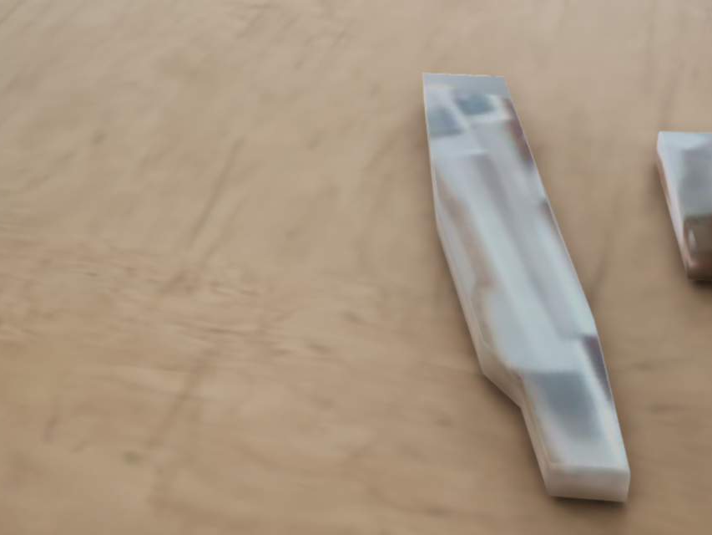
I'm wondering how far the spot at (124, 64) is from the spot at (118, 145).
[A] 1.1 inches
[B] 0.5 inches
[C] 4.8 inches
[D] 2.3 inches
D
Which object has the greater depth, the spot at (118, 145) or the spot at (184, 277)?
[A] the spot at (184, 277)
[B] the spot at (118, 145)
B
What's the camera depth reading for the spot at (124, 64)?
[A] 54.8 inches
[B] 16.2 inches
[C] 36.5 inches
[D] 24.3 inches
B
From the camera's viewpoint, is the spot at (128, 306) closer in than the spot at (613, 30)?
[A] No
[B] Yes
B
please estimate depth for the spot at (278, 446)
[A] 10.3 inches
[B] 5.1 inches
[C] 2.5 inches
A
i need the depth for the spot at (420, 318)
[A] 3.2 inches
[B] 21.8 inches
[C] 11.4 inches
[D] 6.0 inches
C
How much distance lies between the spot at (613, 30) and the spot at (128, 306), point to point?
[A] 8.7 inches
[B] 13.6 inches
A
